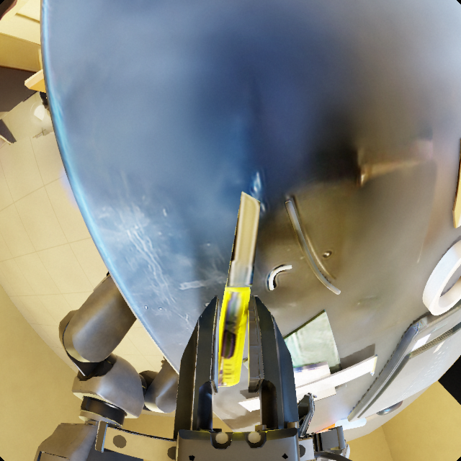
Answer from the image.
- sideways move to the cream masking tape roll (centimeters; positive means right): 21.0
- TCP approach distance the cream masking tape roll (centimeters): 1.7
